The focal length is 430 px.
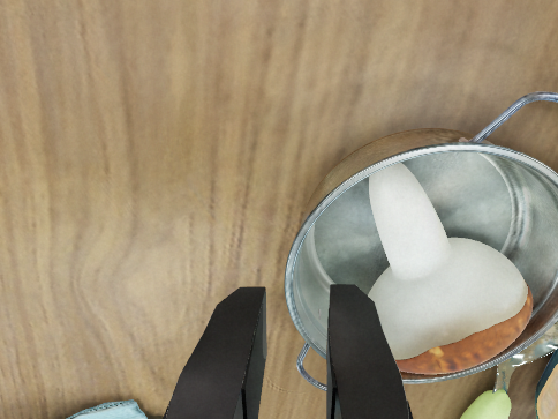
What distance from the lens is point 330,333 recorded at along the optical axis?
10.5cm

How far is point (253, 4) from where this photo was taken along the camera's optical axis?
0.423ft

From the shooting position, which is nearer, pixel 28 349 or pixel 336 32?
pixel 336 32

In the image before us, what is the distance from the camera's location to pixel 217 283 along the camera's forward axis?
18.5 centimetres

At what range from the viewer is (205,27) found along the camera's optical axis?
13.3 centimetres

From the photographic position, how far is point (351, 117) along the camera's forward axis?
0.479 feet

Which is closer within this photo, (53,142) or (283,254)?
(53,142)

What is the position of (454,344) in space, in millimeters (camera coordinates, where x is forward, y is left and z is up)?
(138, -57, -44)

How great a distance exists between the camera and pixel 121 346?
20.5cm

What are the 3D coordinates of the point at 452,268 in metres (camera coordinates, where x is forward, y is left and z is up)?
(0.142, -0.059, -0.020)

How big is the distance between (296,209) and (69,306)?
109 mm

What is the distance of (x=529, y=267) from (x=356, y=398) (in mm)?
109

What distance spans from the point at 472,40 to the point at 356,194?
0.064m

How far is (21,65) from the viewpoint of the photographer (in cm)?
14.1

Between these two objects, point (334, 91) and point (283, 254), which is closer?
point (334, 91)

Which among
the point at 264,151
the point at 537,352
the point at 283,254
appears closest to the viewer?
the point at 264,151

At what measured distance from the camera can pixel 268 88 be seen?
0.142m

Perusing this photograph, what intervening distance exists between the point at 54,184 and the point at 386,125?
12.2cm

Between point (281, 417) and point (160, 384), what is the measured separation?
0.065 m

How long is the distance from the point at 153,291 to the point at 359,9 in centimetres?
13.7

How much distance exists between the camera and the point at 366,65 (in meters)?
0.137

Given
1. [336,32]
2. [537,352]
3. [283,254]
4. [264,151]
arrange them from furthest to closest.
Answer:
[537,352], [283,254], [264,151], [336,32]

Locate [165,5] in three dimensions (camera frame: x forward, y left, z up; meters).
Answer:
(0.130, 0.034, 0.061)
